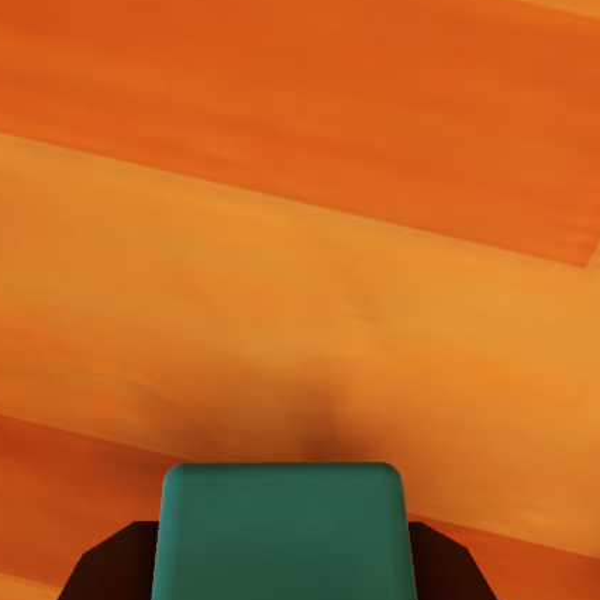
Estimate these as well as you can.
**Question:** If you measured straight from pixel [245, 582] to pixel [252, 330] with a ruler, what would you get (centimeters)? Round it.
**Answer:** That's roughly 4 cm.

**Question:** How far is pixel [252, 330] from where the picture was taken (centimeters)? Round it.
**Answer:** It's roughly 11 cm from the lens.

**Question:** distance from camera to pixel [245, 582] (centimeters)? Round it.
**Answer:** About 8 cm.

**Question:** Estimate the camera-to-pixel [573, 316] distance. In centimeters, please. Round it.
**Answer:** It's about 10 cm away.

